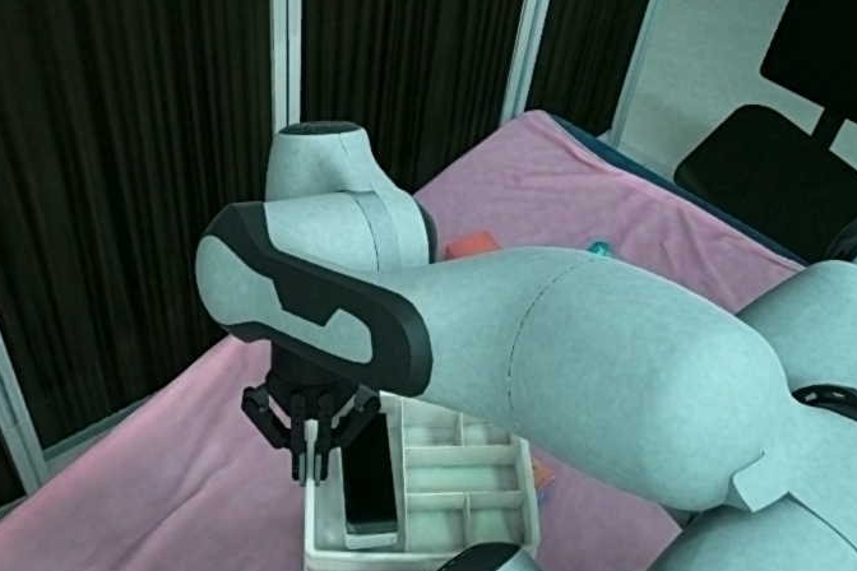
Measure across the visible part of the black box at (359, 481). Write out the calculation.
Physical span ≈ 4.9 cm
Edges: (340, 484), (392, 478)
Apparent span = √((392 - 340)² + (484 - 478)²) = 52 px
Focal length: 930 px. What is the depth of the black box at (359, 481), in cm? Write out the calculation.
Depth = focal length × physical span / apparent span = 930 × 4.9 / 52 = 87.6 cm
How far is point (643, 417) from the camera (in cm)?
41.1
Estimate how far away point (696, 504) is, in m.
0.420
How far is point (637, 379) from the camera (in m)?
0.417
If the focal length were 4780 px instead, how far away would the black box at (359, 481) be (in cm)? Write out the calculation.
Depth = focal length × physical span / apparent span = 4780 × 4.9 / 52 = 450.4 cm
